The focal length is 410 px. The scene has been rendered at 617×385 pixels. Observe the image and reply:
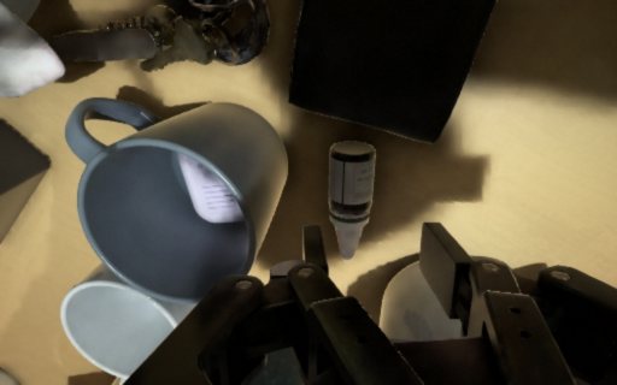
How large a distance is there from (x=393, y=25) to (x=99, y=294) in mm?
238

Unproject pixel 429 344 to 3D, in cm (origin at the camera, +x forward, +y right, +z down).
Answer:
(9.5, 2.8, 3.5)

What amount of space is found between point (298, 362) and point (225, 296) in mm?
30

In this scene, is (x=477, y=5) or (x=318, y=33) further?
(x=318, y=33)

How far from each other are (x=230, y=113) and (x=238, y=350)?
14.3cm

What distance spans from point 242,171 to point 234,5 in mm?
84

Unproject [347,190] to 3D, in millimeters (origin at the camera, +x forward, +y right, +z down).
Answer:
(233, 22, -1)

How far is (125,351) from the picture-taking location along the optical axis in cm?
26.7

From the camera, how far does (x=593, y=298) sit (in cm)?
10.9

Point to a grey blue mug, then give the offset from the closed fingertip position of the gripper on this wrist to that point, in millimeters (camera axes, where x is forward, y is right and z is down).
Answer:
(136, 195), offset (61, -122, -19)

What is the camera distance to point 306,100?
218 mm

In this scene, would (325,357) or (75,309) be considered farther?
(75,309)

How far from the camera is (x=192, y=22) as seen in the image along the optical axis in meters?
0.223

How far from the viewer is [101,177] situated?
19.9 cm

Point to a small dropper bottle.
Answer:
(356, 190)

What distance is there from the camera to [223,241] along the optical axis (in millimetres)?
250

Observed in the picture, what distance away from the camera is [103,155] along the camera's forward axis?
0.179m

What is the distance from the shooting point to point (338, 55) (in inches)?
7.93

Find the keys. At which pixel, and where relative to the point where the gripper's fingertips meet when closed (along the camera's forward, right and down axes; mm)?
[158,21], offset (62, -110, -118)

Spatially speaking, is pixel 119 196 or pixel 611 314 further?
pixel 119 196
